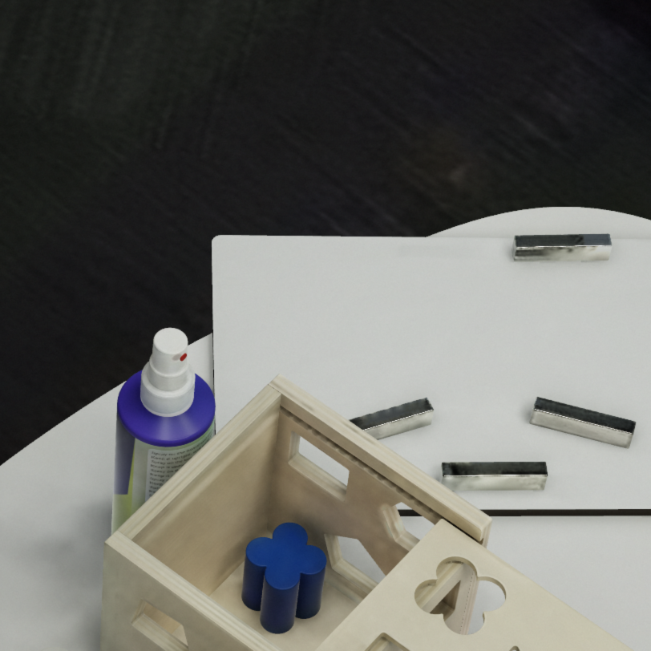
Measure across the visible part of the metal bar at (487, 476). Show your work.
Physical size ≈ 6.2 cm
Edge pixels: (438, 476), (547, 476)
Size in the image = 547 − 438 = 109 px
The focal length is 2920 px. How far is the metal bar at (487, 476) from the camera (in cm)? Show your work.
Depth = focal length × physical size ÷ size in the image = 2920 × 6.2 ÷ 109 = 166.1 cm
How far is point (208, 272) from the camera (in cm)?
275.6
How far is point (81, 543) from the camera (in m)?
1.622
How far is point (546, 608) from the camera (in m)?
1.466
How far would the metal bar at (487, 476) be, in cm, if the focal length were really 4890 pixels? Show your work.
Depth = focal length × physical size ÷ size in the image = 4890 × 6.2 ÷ 109 = 278.1 cm
